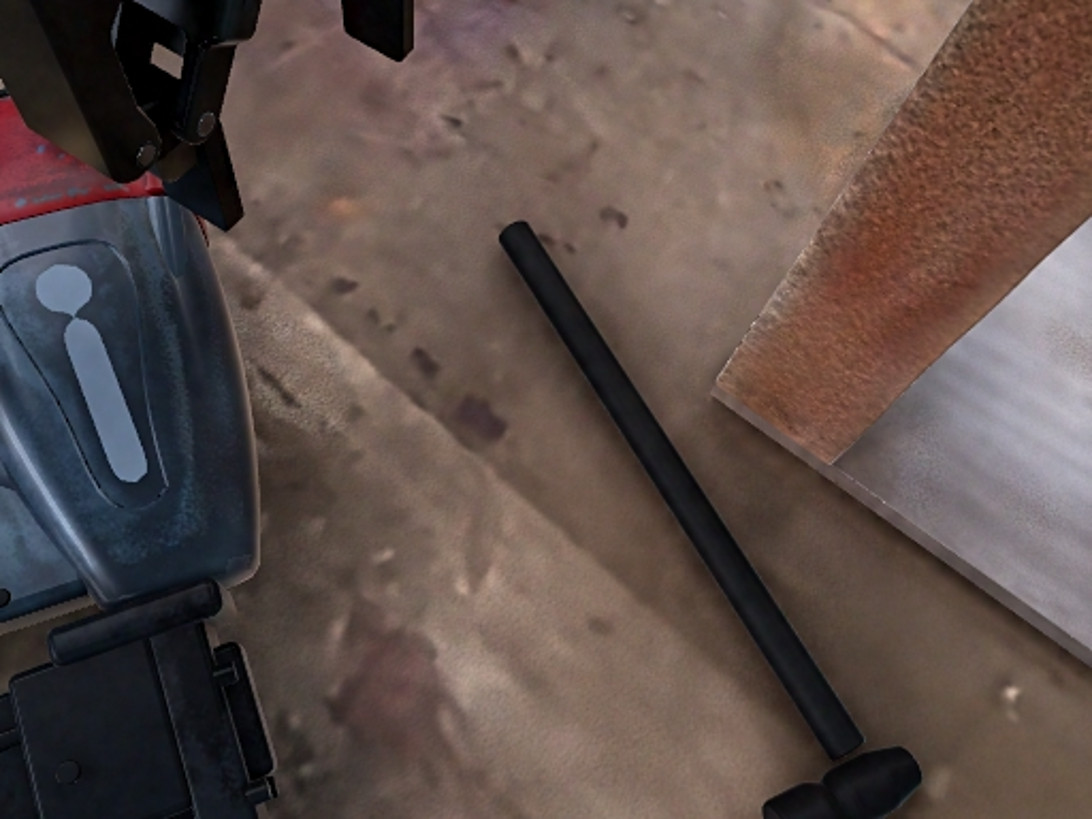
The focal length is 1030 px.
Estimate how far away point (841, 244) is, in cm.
30.0
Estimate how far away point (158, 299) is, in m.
0.326
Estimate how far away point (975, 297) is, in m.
0.282
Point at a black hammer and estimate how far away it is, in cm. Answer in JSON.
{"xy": [700, 530], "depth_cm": 37.1}
